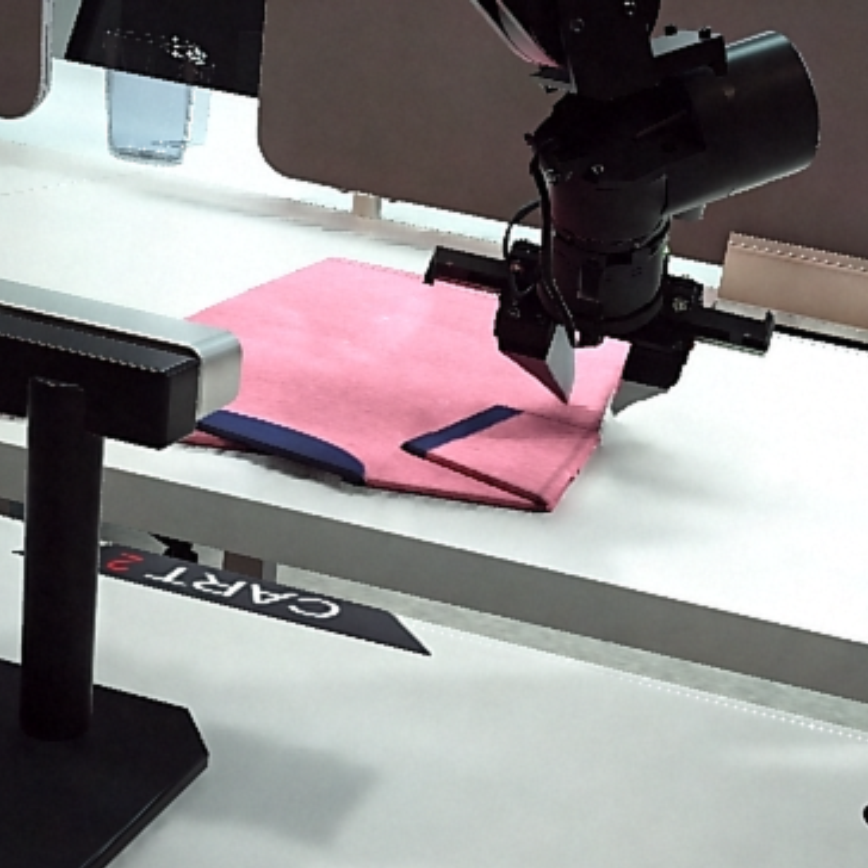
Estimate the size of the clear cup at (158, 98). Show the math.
Real span ≈ 9.3 cm
Edges: (104, 98), (209, 98)
Span in pixels = 209 − 104 = 105 px
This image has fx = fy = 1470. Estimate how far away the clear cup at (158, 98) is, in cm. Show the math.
Distance from the camera = focal length × real span / span in pixels = 1470 × 9.3 / 105 = 130.2 cm
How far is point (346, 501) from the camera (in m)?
0.610
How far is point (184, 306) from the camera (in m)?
0.864
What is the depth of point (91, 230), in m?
1.016
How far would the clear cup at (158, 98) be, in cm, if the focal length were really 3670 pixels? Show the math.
Distance from the camera = focal length × real span / span in pixels = 3670 × 9.3 / 105 = 325.1 cm
